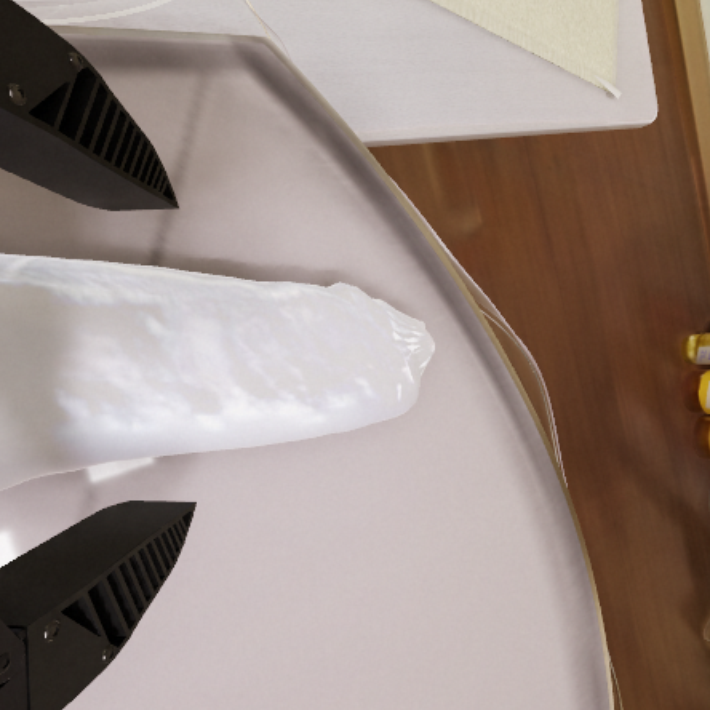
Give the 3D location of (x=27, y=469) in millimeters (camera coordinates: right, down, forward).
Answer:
(-104, 37, 165)

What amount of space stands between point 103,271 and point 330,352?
0.084 meters

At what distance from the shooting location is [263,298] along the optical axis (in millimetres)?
190

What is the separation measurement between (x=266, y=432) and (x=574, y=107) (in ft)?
1.491

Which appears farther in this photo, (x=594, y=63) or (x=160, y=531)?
(x=594, y=63)

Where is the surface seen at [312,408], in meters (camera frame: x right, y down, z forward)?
(-0.016, 0.022, 0.192)

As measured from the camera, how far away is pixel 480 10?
1.279 feet

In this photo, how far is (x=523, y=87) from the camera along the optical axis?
0.414m

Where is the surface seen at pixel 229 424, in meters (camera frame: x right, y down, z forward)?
(-0.046, 0.027, 0.184)

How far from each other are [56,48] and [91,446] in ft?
0.383

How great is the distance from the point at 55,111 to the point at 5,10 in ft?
0.059

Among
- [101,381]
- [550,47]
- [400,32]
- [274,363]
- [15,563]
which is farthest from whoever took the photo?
[550,47]

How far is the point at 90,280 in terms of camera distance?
167mm

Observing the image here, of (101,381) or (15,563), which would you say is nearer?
(15,563)

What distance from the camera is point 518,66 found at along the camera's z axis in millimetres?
411

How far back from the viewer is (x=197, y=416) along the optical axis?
0.180m

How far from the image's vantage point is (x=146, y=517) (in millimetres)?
148

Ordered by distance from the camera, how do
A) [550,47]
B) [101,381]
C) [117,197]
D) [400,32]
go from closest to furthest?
[117,197]
[101,381]
[400,32]
[550,47]

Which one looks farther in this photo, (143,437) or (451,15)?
(451,15)

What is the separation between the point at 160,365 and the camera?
0.176m

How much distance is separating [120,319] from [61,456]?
0.160 ft

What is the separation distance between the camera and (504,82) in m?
0.405

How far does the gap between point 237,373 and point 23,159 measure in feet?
0.293
